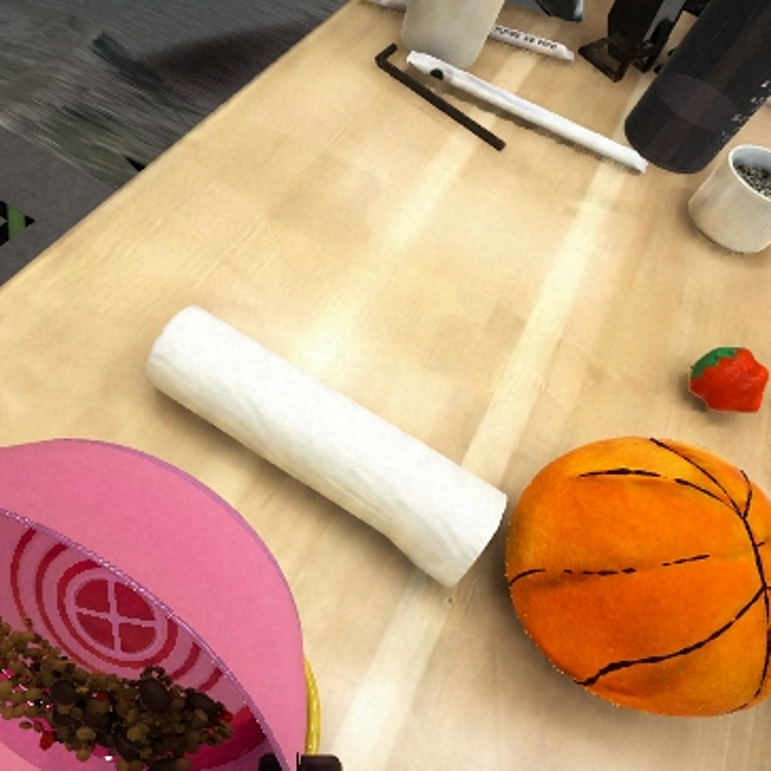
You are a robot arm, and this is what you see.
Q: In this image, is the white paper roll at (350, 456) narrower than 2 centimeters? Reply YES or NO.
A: NO
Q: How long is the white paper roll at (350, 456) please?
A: 20 centimeters
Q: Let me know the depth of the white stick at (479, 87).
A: 59 centimeters
